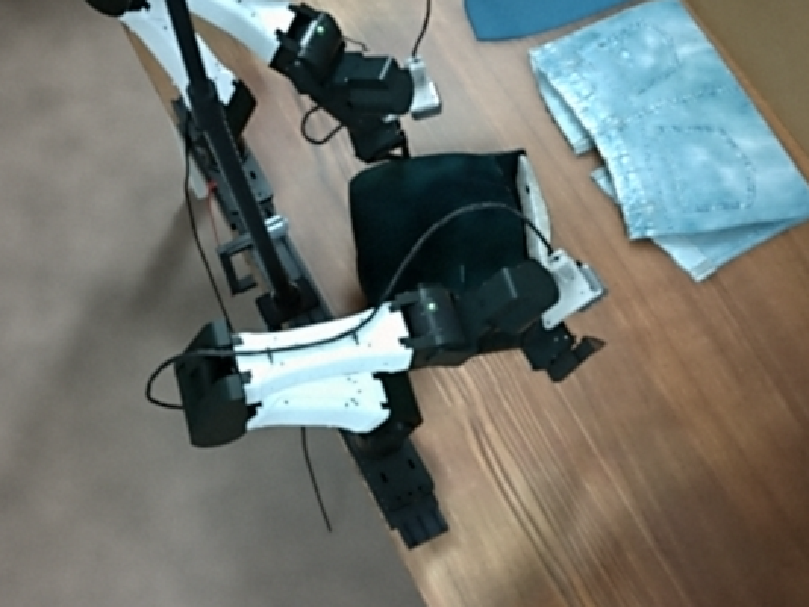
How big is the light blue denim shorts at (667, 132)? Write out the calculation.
Actual size ≈ 42.9 cm
Edges: (596, 21), (744, 251)
Apparent size = √((744 − 596)² + (251 − 21)²) = 274 px
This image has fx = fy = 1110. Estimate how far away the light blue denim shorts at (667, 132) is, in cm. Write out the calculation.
Distance = focal length × actual size ÷ apparent size = 1110 × 42.9 ÷ 274 = 173.8 cm
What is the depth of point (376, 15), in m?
1.784
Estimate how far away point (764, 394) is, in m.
1.504
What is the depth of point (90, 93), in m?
2.670
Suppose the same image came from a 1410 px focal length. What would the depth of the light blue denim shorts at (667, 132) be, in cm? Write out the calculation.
Distance = focal length × actual size ÷ apparent size = 1410 × 42.9 ÷ 274 = 220.8 cm
